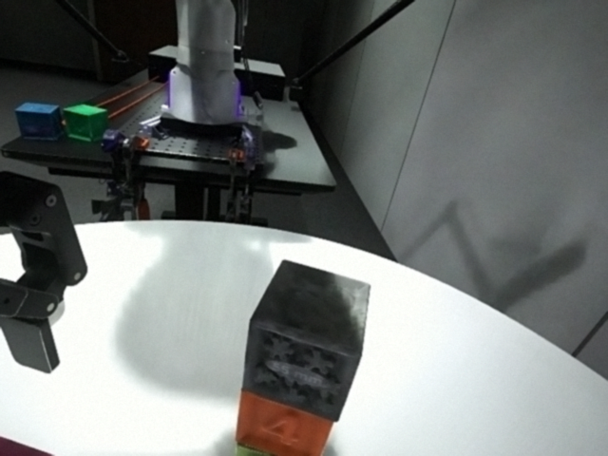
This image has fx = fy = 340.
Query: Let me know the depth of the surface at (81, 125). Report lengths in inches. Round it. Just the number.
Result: 26
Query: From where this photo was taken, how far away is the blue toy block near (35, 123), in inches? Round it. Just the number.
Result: 25
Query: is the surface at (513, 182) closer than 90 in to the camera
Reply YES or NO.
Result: YES.
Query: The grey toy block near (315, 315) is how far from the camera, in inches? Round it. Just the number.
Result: 7
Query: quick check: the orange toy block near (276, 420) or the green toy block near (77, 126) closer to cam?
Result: orange toy block
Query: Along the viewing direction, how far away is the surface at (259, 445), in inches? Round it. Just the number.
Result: 8
